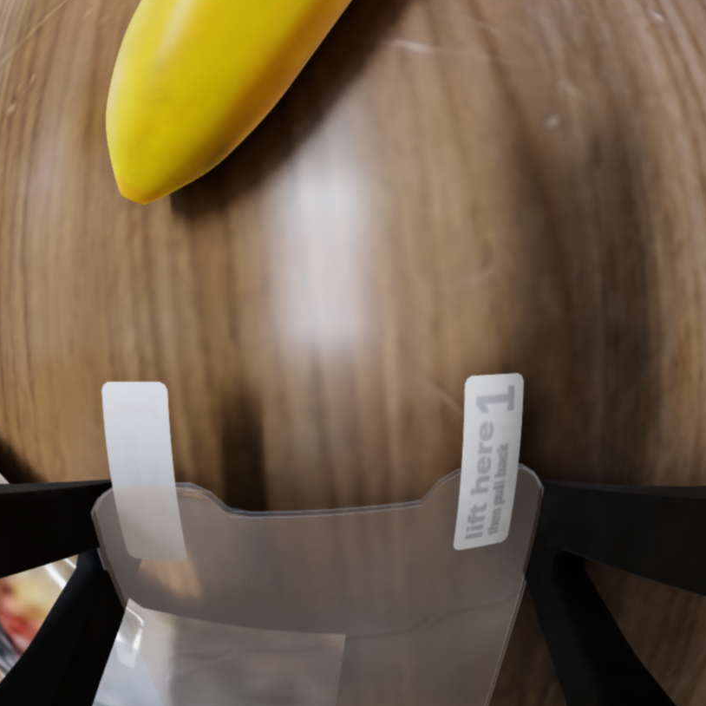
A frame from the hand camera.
Question: Depth estimate for point (404, 244), please.
Answer: 72 millimeters

Question: What distance separates point (459, 320) from the camera?
Answer: 72 millimeters

Question: what's the real distance point (509, 54) to point (368, 237)
Answer: 46 millimeters

Question: Say the depth of point (353, 24).
Answer: 69 millimeters

Question: Guess how far point (509, 54) is from the lens.
Answer: 65 millimeters

Question: Say the depth of point (368, 237).
Answer: 72 millimeters

